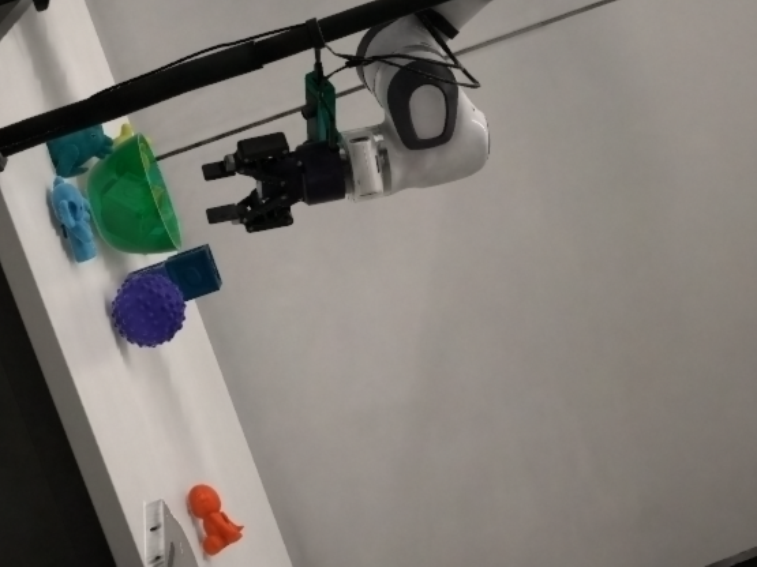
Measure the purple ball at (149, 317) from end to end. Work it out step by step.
True size ≈ 8.3 cm
Opposite edges: (149, 275), (149, 347)
Apparent size = 347 − 275 = 72 px
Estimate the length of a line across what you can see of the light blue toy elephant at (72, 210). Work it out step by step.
True size ≈ 9.7 cm
Opposite edges: (60, 176), (91, 258)
Apparent size = √((91 − 60)² + (258 − 176)²) = 88 px
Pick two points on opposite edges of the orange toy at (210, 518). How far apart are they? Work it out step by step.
True size ≈ 7.9 cm
Opposite edges: (192, 488), (227, 545)
Apparent size = √((227 − 192)² + (545 − 488)²) = 67 px
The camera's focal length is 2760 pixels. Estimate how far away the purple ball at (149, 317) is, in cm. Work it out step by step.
Depth = focal length × true size ÷ apparent size = 2760 × 8.3 ÷ 72 = 318.2 cm
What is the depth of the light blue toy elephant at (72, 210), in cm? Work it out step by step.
Depth = focal length × true size ÷ apparent size = 2760 × 9.7 ÷ 88 = 304.2 cm
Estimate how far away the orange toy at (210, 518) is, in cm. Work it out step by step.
Depth = focal length × true size ÷ apparent size = 2760 × 7.9 ÷ 67 = 325.4 cm
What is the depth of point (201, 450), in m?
3.548
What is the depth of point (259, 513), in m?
3.924
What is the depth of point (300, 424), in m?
4.052
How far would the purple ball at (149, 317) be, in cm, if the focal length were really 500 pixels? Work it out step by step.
Depth = focal length × true size ÷ apparent size = 500 × 8.3 ÷ 72 = 57.6 cm
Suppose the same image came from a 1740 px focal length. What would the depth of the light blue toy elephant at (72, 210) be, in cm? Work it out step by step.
Depth = focal length × true size ÷ apparent size = 1740 × 9.7 ÷ 88 = 191.8 cm
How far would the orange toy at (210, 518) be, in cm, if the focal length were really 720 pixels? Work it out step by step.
Depth = focal length × true size ÷ apparent size = 720 × 7.9 ÷ 67 = 84.9 cm
